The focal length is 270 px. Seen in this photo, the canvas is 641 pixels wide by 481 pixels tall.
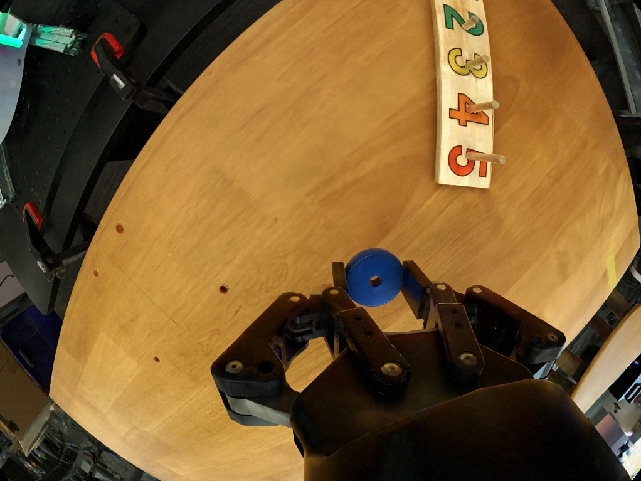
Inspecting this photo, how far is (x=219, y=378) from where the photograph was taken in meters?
0.072

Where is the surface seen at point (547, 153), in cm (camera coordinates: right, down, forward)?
(24.2, -9.2, 20.8)

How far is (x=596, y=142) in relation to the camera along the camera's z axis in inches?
7.84

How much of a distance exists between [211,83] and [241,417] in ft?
0.775

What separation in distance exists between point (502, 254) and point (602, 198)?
7.96 inches

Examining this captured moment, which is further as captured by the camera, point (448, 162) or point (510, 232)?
point (510, 232)

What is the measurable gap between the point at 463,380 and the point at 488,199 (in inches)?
8.35

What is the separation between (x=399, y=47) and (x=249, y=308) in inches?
10.98

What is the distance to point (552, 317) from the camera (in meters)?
0.271

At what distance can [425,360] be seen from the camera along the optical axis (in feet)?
0.266

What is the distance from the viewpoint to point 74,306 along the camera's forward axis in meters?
0.261

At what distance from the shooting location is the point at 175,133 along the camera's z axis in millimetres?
204

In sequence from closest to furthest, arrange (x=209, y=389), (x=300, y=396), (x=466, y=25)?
(x=300, y=396)
(x=466, y=25)
(x=209, y=389)

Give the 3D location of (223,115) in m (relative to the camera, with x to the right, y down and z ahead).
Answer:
(-0.081, -0.105, 0.201)

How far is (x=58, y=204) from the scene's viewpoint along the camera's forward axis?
0.216m

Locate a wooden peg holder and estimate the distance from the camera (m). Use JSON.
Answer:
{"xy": [461, 21], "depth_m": 0.162}

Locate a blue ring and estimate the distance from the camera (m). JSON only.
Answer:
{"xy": [368, 261], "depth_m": 0.156}

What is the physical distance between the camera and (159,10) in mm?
162

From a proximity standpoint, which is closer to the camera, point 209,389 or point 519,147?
point 519,147
